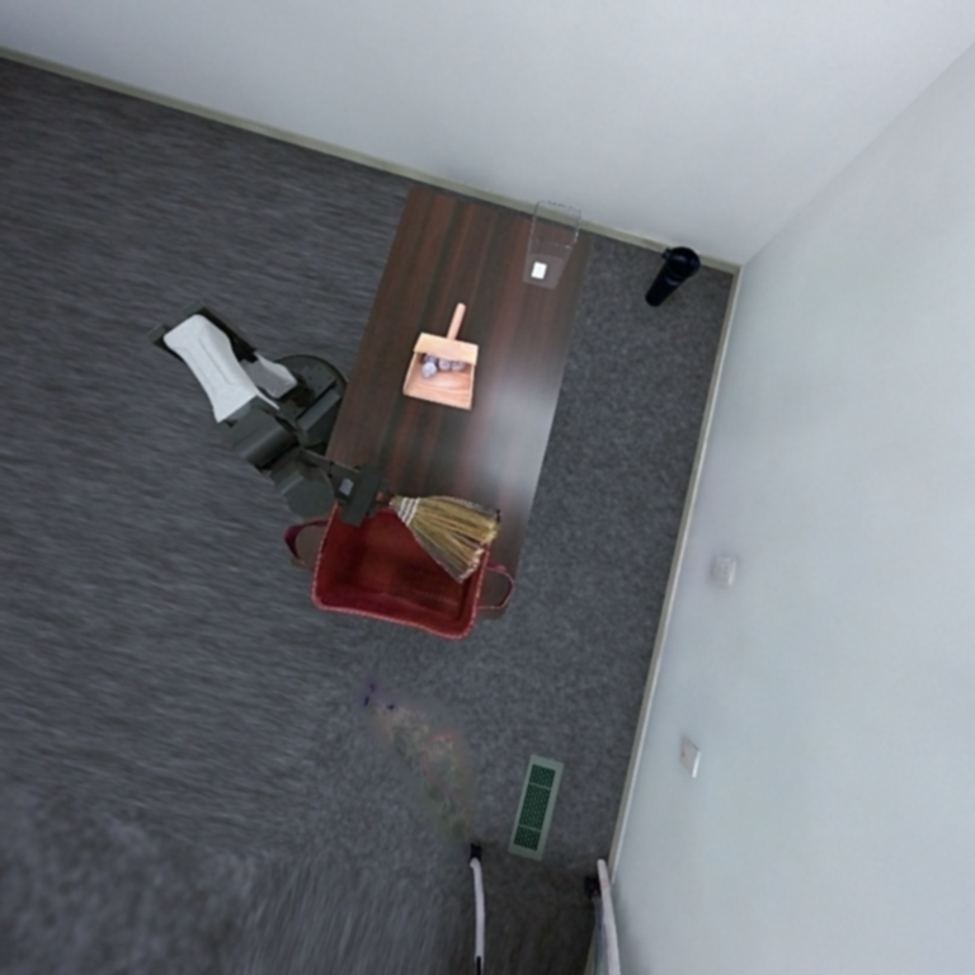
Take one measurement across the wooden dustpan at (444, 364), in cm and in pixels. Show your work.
Physical size: about 28.5 cm
Edges: (436, 402), (459, 303)
Size in the image = sqrt((459 - 436)^2 + (402 - 303)^2) = 102 px
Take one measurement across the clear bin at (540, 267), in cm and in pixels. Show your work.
Physical size: about 11.2 cm
Edges: (529, 240), (571, 250)
Size in the image = sqrt((571 - 529)^2 + (250 - 240)^2) = 43 px
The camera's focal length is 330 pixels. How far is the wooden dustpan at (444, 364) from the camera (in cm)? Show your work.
Distance from the camera = focal length * physical size / size in the image = 330 * 28.5 / 102 = 92.2 cm
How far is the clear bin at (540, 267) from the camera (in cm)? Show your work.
Distance from the camera = focal length * physical size / size in the image = 330 * 11.2 / 43 = 86.0 cm
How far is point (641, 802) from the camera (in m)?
1.420
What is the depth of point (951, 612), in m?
0.694
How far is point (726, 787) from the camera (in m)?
1.067
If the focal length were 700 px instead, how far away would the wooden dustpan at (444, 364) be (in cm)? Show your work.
Distance from the camera = focal length * physical size / size in the image = 700 * 28.5 / 102 = 195.6 cm
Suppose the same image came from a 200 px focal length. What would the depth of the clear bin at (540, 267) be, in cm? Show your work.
Distance from the camera = focal length * physical size / size in the image = 200 * 11.2 / 43 = 52.1 cm
